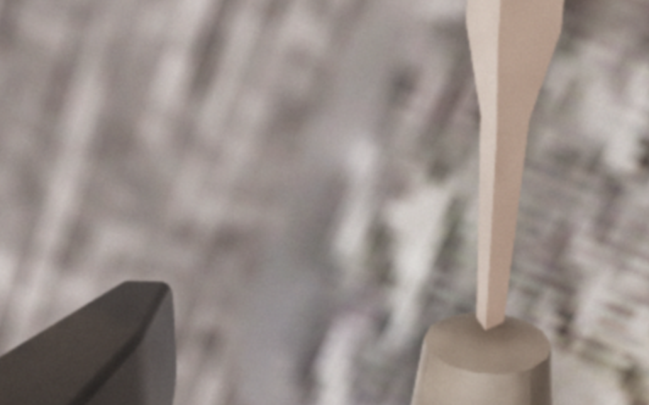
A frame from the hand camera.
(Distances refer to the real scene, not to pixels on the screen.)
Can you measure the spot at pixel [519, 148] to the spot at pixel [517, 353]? Measured point to point, the spot at pixel [519, 148] and the spot at pixel [517, 353] are 1.9 centimetres apart.
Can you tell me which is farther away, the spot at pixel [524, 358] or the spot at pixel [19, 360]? Out of the spot at pixel [524, 358] and the spot at pixel [19, 360], the one further from the camera is the spot at pixel [524, 358].
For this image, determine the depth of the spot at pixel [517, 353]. The camera is separated from the spot at pixel [517, 353] by 11.5 centimetres.
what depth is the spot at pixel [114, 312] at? The spot at pixel [114, 312] is at a depth of 9.9 centimetres.
